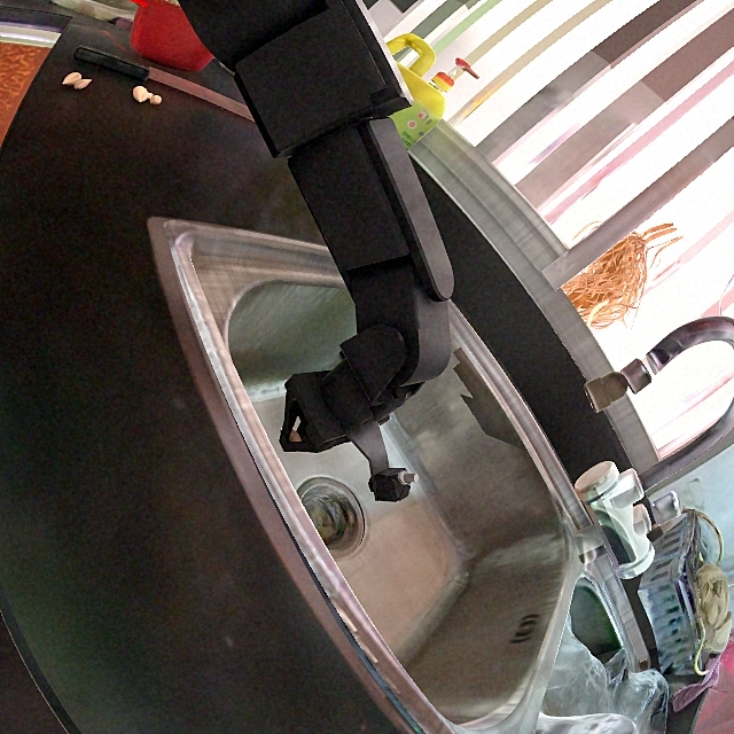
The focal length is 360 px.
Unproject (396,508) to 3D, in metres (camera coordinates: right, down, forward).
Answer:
(0.041, 0.199, 0.482)

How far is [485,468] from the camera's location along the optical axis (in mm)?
479

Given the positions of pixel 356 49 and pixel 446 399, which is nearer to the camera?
pixel 356 49

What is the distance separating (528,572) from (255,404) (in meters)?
0.405

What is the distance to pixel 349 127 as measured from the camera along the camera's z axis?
7.85 inches

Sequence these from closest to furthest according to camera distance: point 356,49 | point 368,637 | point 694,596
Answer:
point 368,637
point 356,49
point 694,596

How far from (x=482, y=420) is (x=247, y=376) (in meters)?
0.314

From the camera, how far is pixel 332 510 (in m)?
0.460

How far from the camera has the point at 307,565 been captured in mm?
145

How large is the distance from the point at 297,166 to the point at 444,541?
51.1cm

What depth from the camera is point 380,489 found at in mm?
306

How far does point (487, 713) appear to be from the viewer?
0.568 feet

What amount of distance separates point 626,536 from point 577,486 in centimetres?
9.5

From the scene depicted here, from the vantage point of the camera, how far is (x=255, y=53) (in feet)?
0.551

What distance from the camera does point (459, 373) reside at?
496 mm

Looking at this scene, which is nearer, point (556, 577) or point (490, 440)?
point (556, 577)

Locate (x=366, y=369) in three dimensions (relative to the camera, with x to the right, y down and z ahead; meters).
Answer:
(0.000, 0.002, 0.275)

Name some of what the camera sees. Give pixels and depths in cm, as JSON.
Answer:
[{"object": "chrome tap spout", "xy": [700, 327], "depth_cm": 21.4}, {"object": "cleaver", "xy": [106, 59], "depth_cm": 23.6}]
